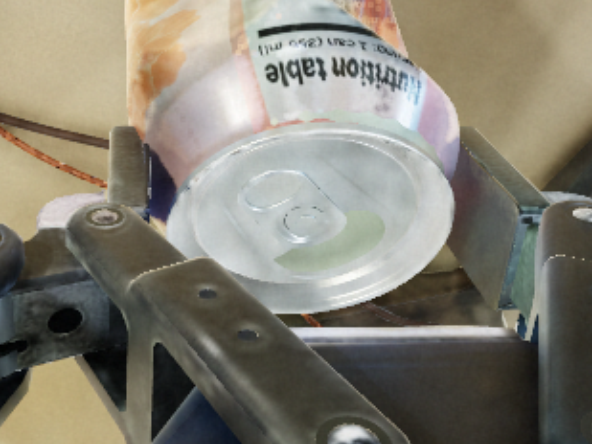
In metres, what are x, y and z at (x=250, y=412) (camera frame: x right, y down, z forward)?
(-0.005, 0.019, 0.079)

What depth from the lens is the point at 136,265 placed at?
0.346ft

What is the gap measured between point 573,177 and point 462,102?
0.071 metres

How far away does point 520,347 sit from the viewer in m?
0.105

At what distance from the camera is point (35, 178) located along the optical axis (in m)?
0.349

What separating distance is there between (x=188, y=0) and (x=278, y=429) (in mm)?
106

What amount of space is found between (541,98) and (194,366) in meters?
0.306

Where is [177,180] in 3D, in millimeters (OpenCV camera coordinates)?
(-22, -8, 142)

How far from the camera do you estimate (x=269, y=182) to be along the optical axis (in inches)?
5.66

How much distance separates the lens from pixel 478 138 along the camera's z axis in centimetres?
16.3

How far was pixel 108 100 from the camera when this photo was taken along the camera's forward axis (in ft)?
1.052

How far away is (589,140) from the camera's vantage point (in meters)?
0.388

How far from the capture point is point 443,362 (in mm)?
100

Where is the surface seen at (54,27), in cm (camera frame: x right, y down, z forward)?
(-9.4, -7.6, 28.8)

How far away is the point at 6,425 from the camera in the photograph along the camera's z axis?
52.3cm
